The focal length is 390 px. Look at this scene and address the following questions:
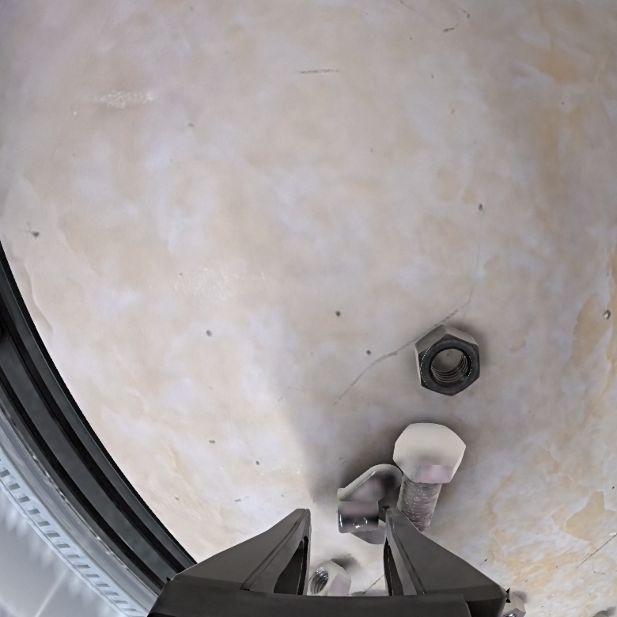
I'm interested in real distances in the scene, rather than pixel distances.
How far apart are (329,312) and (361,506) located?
77 millimetres

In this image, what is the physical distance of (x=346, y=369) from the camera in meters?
0.138

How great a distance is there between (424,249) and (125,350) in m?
0.121

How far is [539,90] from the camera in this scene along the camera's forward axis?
3.95 inches

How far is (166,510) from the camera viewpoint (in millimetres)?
173

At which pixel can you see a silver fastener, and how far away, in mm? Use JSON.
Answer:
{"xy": [365, 525], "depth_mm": 136}

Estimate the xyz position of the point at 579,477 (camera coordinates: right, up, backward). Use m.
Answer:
(0.126, -0.077, -0.138)

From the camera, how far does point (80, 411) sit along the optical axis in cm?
16.6

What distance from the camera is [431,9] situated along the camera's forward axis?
9.8 centimetres

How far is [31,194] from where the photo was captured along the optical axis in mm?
135

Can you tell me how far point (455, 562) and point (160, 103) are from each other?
169 millimetres

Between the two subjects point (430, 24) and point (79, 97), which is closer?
point (430, 24)

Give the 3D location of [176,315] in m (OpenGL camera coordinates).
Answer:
(-0.050, -0.002, -0.140)

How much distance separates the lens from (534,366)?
0.417 feet

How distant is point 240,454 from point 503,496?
0.120m

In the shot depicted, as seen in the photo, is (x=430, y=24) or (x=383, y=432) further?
(x=383, y=432)

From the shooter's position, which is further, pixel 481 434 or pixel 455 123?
pixel 481 434

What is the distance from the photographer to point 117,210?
0.132m

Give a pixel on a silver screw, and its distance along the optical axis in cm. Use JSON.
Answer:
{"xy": [435, 448], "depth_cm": 12.5}

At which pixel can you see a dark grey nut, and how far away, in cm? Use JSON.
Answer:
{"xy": [463, 372], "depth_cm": 12.3}
